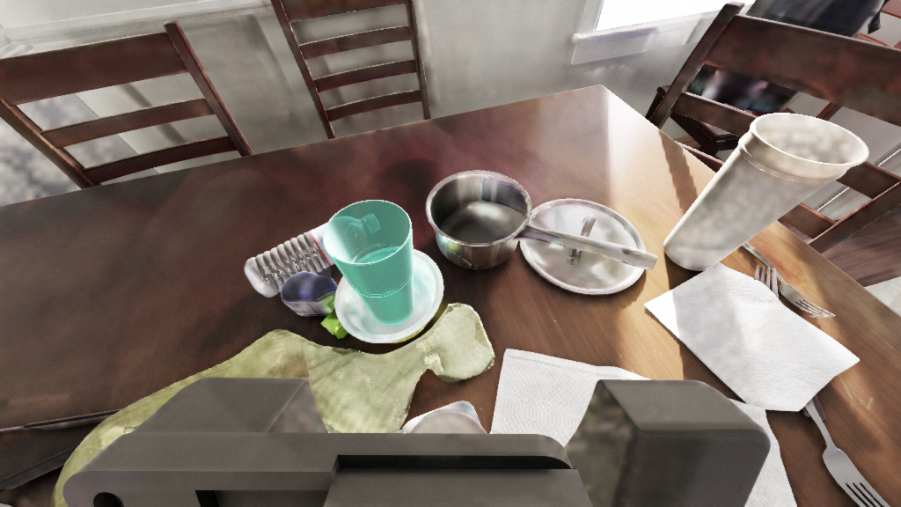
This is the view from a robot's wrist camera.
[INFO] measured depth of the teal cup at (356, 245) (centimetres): 35
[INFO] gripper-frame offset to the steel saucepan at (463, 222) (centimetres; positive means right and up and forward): 3, 3, 39
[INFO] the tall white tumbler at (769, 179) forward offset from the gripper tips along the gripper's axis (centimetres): 20
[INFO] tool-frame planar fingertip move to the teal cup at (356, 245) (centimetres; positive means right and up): -11, 3
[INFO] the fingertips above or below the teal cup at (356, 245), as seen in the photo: below
